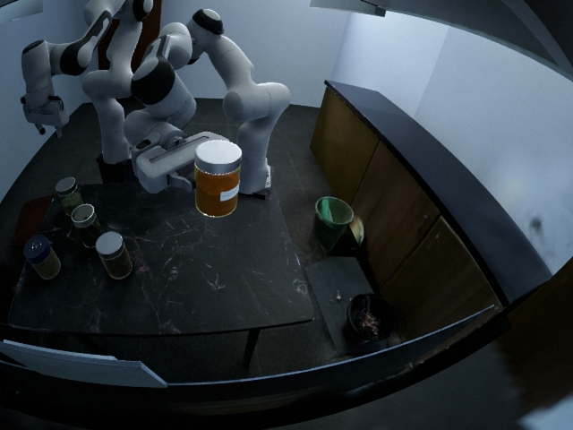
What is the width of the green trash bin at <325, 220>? about 21.5 cm
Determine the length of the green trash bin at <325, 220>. about 37.8 cm
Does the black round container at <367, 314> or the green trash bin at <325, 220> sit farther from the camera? the green trash bin
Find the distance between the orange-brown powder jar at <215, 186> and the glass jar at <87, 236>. about 53.3 cm
